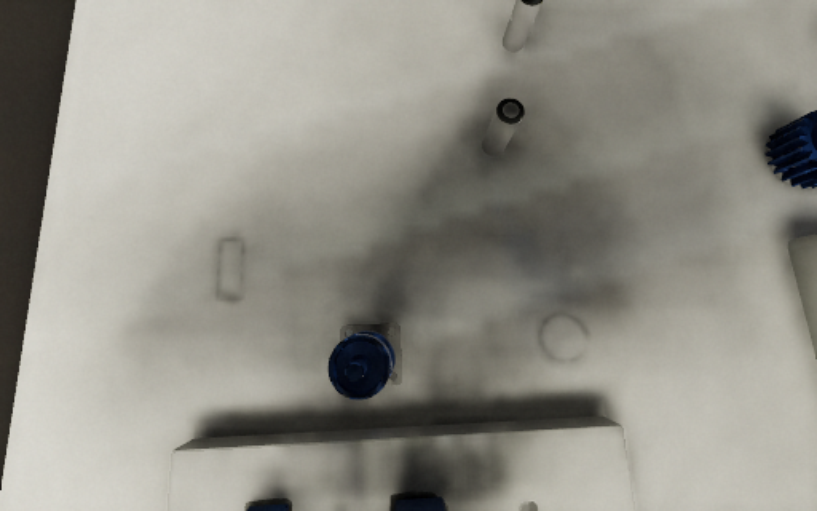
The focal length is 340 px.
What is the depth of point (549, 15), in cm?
12.3
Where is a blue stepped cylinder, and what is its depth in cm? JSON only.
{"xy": [356, 374], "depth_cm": 6.7}
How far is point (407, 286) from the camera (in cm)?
10.5
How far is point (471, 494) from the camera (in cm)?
8.7
